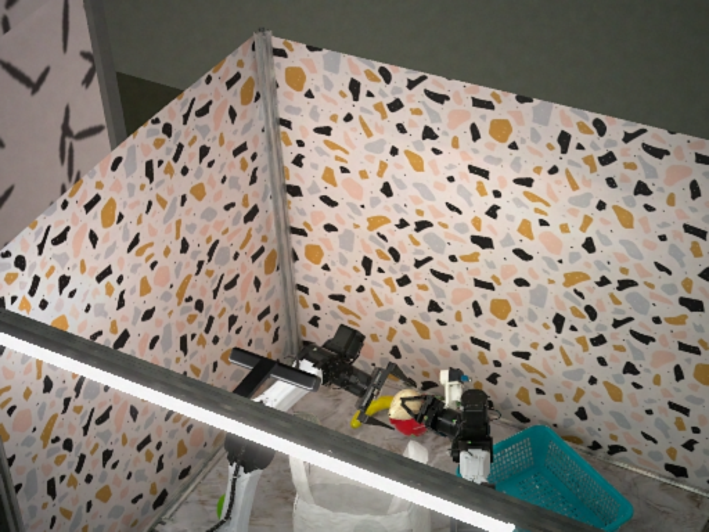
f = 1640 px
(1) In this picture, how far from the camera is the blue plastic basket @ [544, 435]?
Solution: 3.82 meters.
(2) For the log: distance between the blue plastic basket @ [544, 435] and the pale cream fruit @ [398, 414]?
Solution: 0.41 meters.
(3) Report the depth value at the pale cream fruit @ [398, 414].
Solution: 3.62 meters.
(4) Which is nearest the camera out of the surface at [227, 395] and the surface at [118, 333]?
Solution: The surface at [227, 395].
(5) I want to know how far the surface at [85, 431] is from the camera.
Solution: 3.55 meters.
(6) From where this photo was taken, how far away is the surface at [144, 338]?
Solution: 3.67 meters.
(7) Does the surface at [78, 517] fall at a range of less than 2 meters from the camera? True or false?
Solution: False.
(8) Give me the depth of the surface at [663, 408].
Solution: 3.74 meters.
